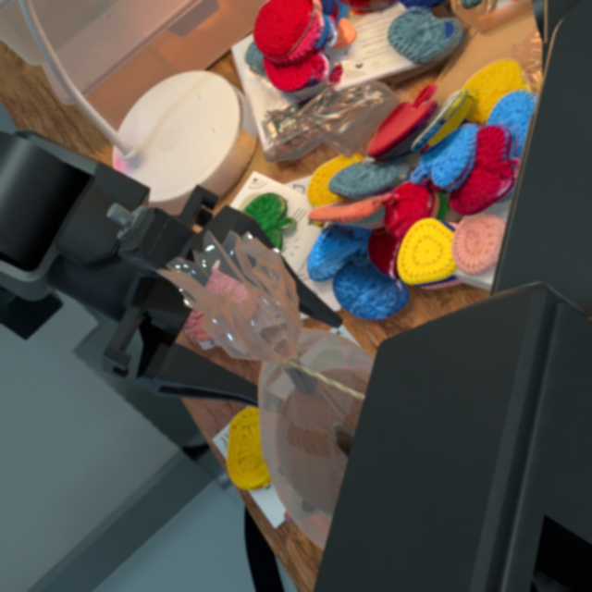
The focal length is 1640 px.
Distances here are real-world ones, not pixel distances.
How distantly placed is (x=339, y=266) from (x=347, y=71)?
13.1 cm

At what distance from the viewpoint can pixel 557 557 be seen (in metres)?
0.50

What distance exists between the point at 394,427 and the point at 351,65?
0.51m

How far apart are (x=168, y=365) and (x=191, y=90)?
0.29 meters

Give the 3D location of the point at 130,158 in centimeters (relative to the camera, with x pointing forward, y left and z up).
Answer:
(104.4, 10.5, 8.8)

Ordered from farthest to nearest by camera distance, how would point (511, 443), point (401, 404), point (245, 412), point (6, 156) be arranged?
point (245, 412) → point (6, 156) → point (401, 404) → point (511, 443)

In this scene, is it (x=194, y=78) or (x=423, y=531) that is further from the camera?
(x=194, y=78)

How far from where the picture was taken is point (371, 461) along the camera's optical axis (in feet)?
1.73

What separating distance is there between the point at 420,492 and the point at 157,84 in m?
0.62

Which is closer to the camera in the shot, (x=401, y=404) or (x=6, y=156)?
(x=401, y=404)

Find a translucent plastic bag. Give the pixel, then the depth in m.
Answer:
(243, 289), 0.676 m

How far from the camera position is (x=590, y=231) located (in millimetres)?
551

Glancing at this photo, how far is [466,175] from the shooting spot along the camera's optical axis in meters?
0.91

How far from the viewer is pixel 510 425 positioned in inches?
18.97

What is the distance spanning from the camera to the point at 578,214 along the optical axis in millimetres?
558

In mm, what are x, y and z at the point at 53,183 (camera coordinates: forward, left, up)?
(843, 125, 58)

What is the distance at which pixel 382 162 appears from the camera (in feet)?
3.19

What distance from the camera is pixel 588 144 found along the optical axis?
0.57 meters
